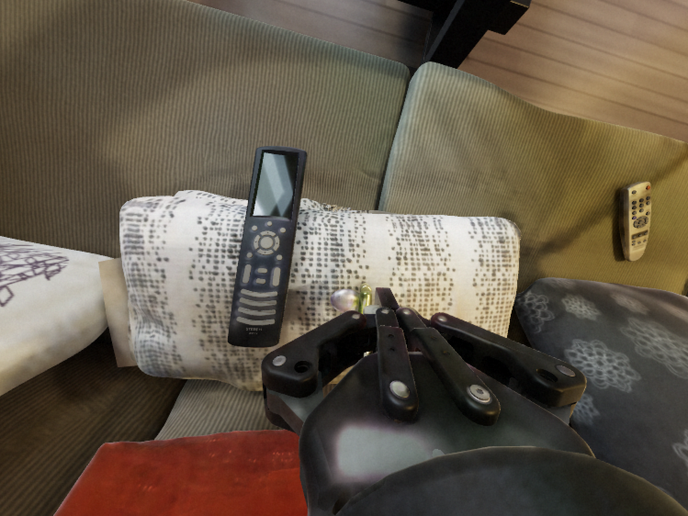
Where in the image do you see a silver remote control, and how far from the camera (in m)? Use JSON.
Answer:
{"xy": [632, 223], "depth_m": 0.409}

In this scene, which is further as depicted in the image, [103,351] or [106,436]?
[103,351]

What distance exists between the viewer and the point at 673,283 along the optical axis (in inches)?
18.98

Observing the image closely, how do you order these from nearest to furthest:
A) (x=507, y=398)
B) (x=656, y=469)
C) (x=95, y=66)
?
(x=507, y=398) → (x=656, y=469) → (x=95, y=66)

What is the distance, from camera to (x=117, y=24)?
346 mm

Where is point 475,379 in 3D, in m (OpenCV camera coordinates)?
(0.046, 0.042, 0.069)

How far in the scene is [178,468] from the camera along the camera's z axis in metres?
0.195

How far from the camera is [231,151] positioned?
385 mm

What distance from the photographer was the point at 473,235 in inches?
11.20

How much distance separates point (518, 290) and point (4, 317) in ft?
2.651

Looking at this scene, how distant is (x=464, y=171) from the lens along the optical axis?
38.8cm

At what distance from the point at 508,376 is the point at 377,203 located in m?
0.385

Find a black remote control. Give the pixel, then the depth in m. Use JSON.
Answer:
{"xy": [275, 173], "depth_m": 0.247}

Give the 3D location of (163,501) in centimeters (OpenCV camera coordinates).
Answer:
(-15.4, 21.0, 17.7)

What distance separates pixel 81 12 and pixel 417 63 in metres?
0.936

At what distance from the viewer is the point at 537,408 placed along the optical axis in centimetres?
6.6

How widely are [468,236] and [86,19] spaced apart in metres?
0.696

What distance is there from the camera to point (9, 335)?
0.736 ft

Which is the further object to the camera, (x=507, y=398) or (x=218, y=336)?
(x=218, y=336)
